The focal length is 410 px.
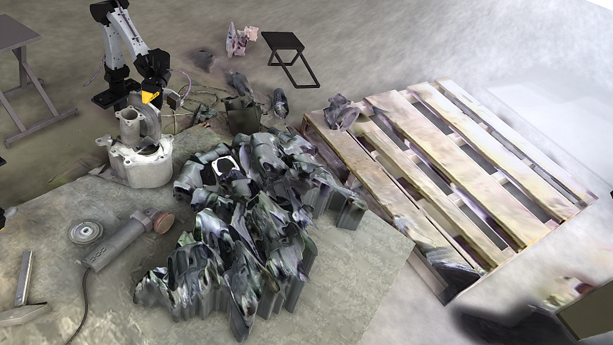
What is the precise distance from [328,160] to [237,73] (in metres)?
0.726

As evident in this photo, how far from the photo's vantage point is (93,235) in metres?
1.295

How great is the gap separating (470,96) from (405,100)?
440mm

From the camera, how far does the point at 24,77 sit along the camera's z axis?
175.0cm

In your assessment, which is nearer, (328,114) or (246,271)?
(246,271)

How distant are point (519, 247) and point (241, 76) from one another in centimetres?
152.4

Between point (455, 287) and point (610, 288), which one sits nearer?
point (455, 287)

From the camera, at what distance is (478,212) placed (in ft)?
5.660

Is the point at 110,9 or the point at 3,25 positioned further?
the point at 3,25

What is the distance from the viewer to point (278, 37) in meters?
2.043

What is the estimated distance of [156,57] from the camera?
4.540 ft

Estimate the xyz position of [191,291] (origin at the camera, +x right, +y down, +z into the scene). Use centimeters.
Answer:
(-31.1, 32.1, 110.1)

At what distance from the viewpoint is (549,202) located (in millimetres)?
1847

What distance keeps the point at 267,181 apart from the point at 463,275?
79.3 centimetres

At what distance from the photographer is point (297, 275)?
110.5 centimetres

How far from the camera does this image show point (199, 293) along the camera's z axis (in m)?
1.097

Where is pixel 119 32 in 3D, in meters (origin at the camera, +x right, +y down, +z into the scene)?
(-0.667, -0.500, 1.452)
